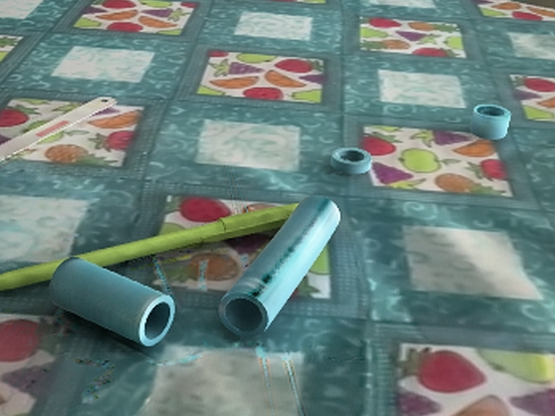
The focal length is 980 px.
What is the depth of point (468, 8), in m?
0.814
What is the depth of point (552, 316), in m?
0.415
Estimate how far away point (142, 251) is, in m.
0.426
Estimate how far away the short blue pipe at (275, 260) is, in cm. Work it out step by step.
Real size ≈ 2.1 cm
Opposite edges: (261, 250), (301, 281)
Apparent size = √((301 - 261)² + (281 - 250)²) = 51 px
Distance from the camera = focal length · real size / apparent size = 980 · 2.1 / 51 = 40.4 cm
